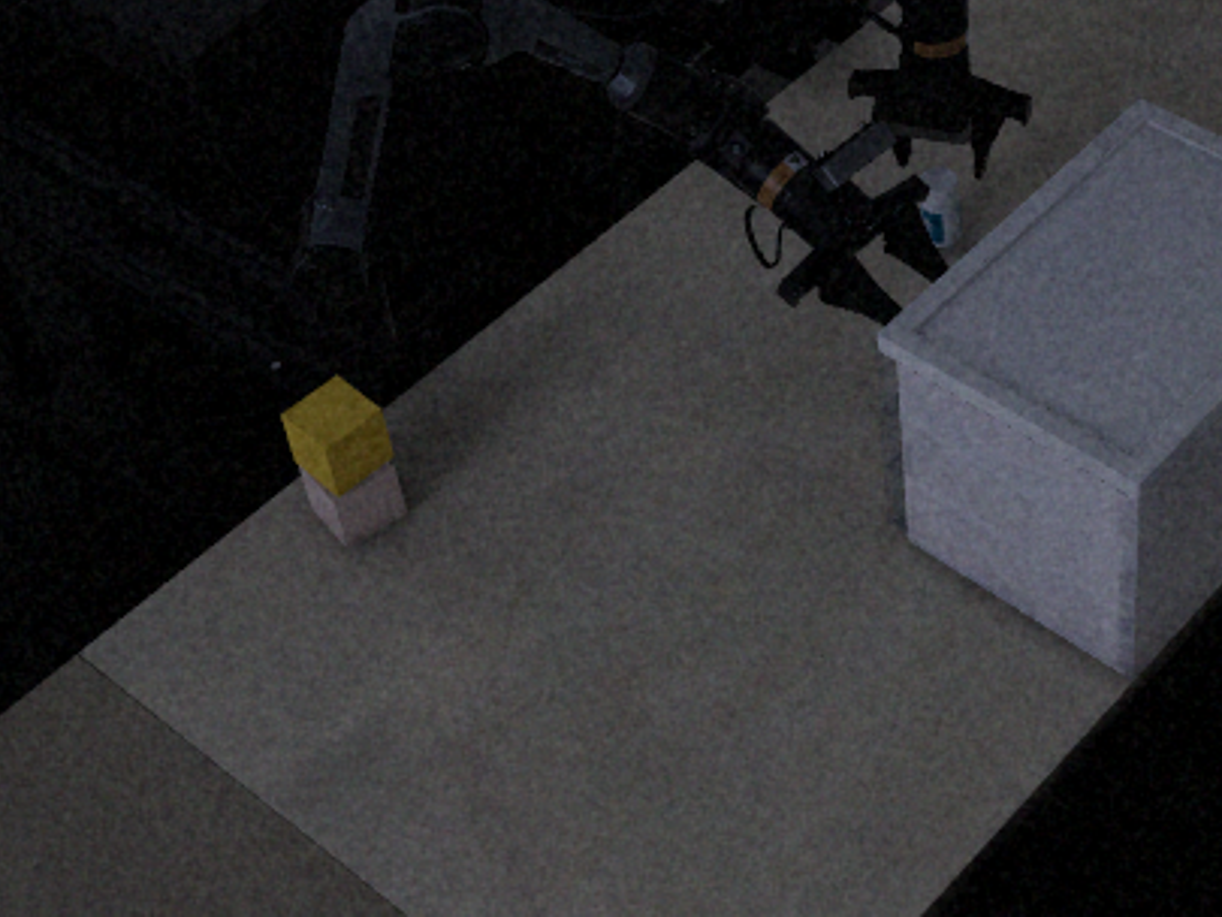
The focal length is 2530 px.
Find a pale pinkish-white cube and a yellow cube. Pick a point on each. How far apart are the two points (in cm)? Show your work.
Pale pinkish-white cube: pixel (381, 505), depth ~ 213.3 cm
Yellow cube: pixel (345, 453), depth ~ 207.8 cm
Gap in the image plane ~ 5.3 cm
Depth gap = 213.3 - 207.8 = 5.5 cm
Straight-line distance = sqrt(gap in the image plane**2 + depth gap**2) = sqrt(5.3**2 + 5.5**2) = 7.6 cm
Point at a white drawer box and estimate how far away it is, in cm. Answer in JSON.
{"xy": [1069, 466], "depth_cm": 187.0}
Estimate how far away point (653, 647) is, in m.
2.039
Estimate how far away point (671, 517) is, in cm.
213.7
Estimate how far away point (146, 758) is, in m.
1.993
